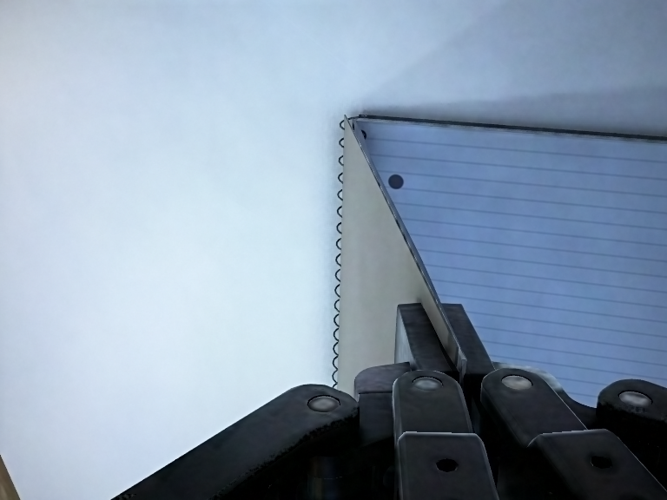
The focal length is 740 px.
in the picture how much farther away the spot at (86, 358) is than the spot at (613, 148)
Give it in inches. 4.6 in
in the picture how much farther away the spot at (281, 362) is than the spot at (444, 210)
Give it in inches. 2.4 in
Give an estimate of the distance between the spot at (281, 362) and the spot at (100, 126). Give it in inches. 5.9 in
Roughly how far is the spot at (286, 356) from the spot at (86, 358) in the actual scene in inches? 4.7 in
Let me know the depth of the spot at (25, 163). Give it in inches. 14.8 in
